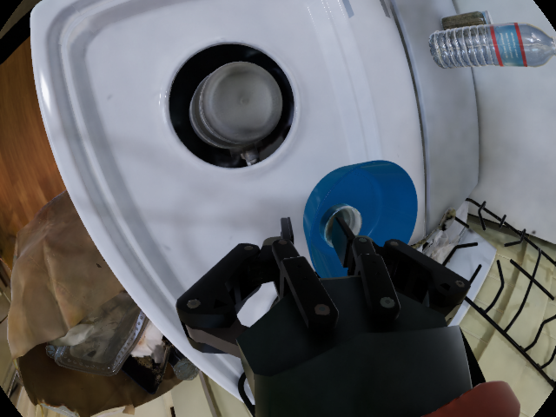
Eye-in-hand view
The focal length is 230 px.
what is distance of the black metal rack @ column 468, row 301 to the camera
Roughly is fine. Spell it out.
twenty-six centimetres
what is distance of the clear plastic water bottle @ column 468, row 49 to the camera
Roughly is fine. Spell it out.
fifteen centimetres
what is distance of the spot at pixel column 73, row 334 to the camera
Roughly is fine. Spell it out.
twenty centimetres
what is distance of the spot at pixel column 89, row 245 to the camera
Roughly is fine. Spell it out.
twenty-six centimetres
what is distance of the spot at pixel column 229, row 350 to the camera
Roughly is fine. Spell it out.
seven centimetres
